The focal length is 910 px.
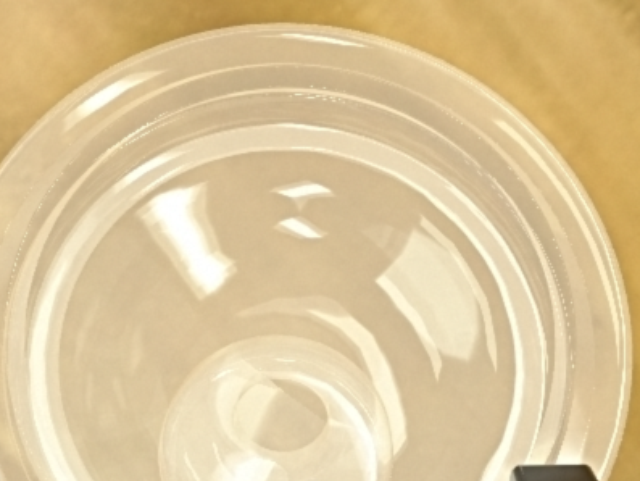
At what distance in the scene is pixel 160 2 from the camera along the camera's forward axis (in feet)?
0.41

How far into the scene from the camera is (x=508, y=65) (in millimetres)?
126

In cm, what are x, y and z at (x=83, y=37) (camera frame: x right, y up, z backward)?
(-3.2, 2.8, -12.6)

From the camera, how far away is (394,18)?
0.409 feet

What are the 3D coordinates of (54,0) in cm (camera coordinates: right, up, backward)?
(-3.6, 3.2, -12.5)

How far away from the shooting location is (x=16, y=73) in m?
0.13

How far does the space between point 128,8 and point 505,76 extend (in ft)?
0.17

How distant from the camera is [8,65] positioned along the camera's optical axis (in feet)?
0.42

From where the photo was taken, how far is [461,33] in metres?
0.12

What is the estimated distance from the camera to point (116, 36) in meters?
0.13

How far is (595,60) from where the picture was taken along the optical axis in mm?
125

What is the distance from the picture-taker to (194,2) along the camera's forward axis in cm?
12.5

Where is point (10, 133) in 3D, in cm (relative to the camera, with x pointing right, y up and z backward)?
(-4.3, 1.5, -12.9)
